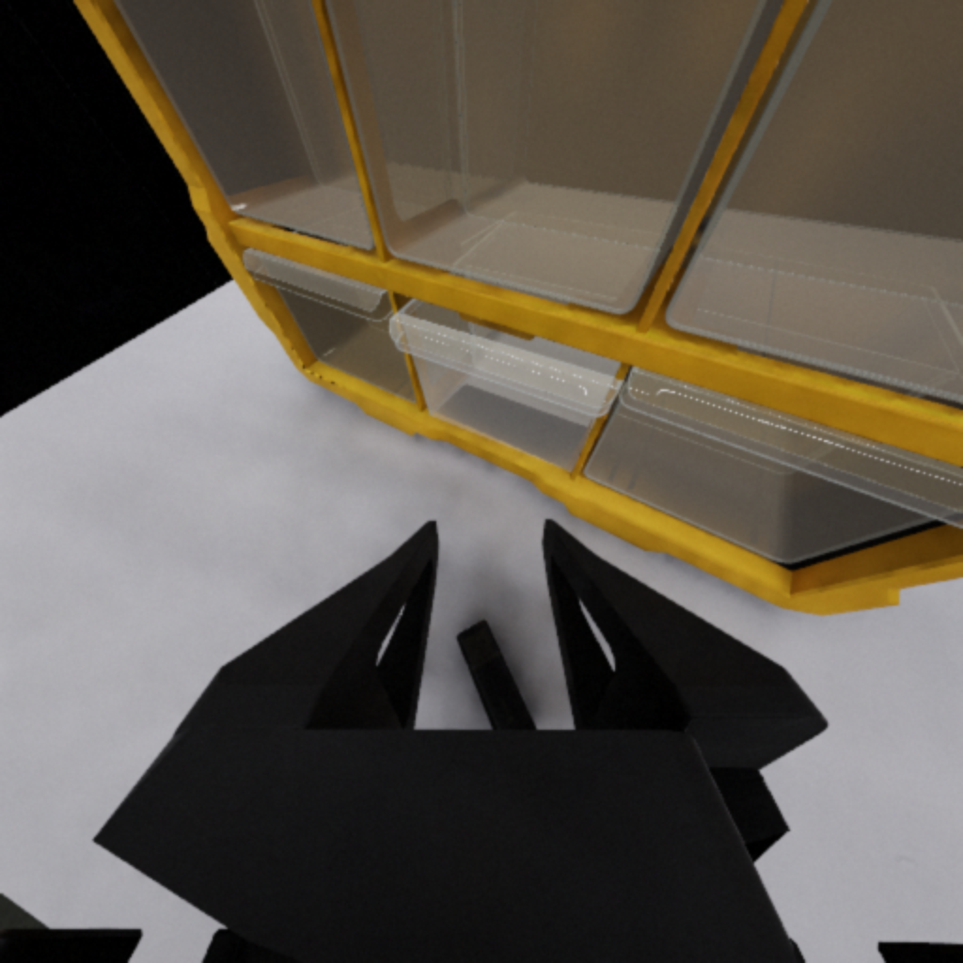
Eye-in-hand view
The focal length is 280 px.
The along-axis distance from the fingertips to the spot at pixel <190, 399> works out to 169 millimeters.
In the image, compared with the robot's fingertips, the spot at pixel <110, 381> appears higher.
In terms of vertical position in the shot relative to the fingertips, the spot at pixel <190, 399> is further up.
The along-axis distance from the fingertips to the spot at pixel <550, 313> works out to 38 millimeters.
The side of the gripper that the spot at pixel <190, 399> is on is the left.
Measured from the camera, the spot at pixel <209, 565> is 176 millimeters away.
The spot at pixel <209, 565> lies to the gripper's left.
